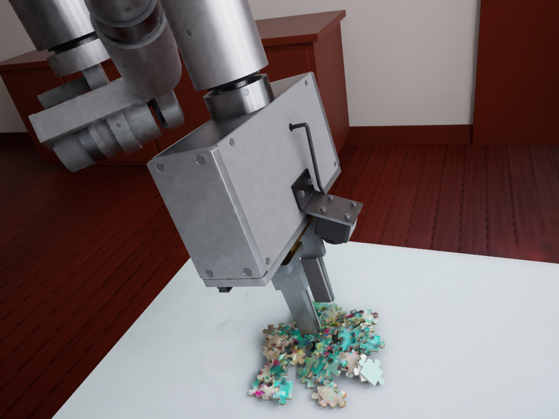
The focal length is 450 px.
> If you measured from the camera, how much farther would point (x=106, y=243) be than point (x=172, y=46)?
1.58 m.
> Estimate depth: point (x=482, y=43).
1.93 m.
> Between point (x=189, y=9) and point (x=467, y=27), what's closest to the camera?
Point (x=189, y=9).
> Using depth, how far is point (x=106, y=243) from point (x=172, y=46)?
1.74 m.
> Please report the distance between the lens and point (x=418, y=217).
1.75 m.
> Checking: how far is point (x=1, y=334) from my camera right now?
1.57 m.
